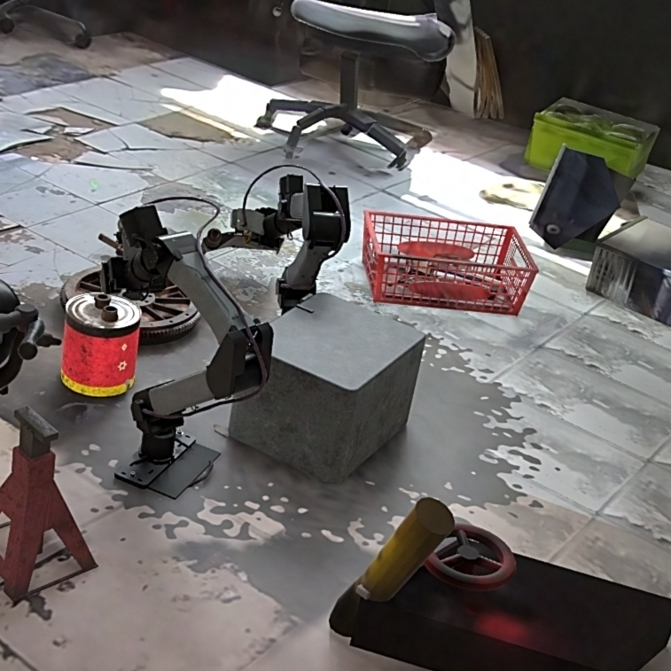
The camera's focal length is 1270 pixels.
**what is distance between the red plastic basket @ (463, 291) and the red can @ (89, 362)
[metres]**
Best guess: 1.04 m.

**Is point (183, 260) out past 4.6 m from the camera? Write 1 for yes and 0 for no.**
0

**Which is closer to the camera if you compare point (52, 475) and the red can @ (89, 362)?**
Point (52, 475) is nearer the lens.

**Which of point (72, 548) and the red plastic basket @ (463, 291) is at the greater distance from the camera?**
The red plastic basket @ (463, 291) is deeper.

